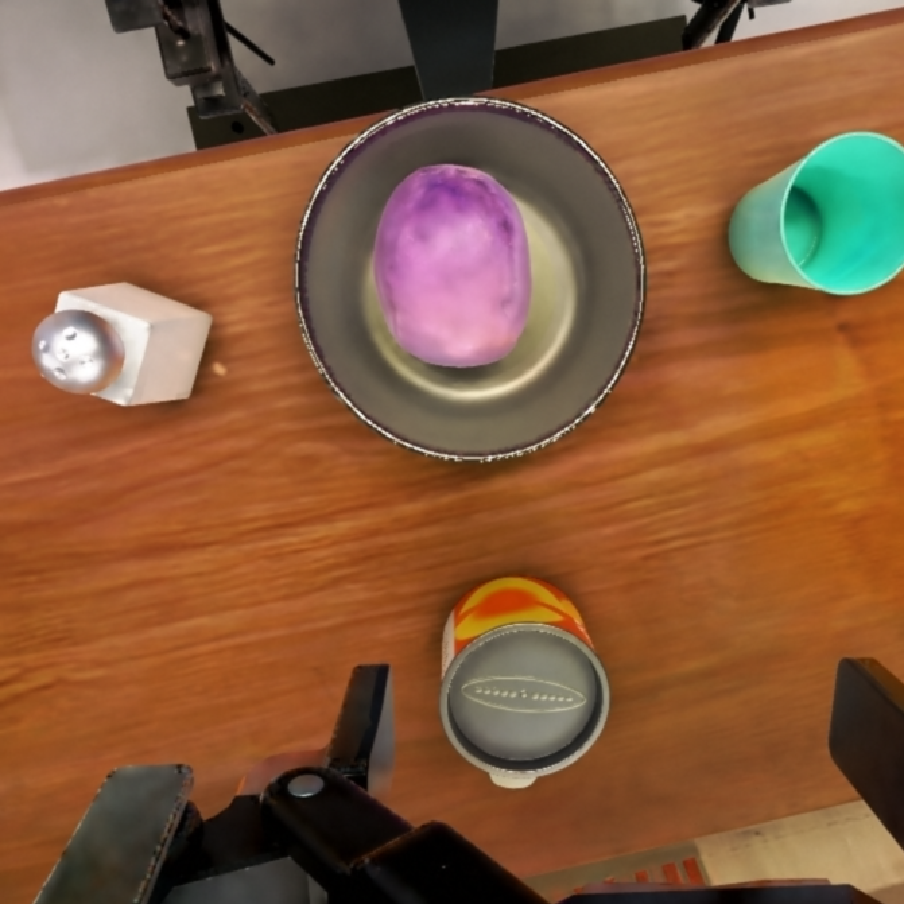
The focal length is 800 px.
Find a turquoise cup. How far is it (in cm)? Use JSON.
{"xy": [818, 240], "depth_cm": 32.1}
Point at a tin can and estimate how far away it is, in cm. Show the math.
Location: (515, 590)
Edge pixels: (443, 632), (576, 609)
Size in pixels = √((576 - 443)² + (632 - 609)²) = 135 px
Actual size ≈ 5.7 cm
Distance from the camera = focal length · actual size / size in pixels = 800 · 5.7 / 135 = 33.8 cm
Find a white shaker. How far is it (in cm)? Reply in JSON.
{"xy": [82, 340], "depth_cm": 23.7}
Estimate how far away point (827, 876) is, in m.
0.390
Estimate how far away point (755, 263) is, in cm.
29.9
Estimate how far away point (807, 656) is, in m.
0.372
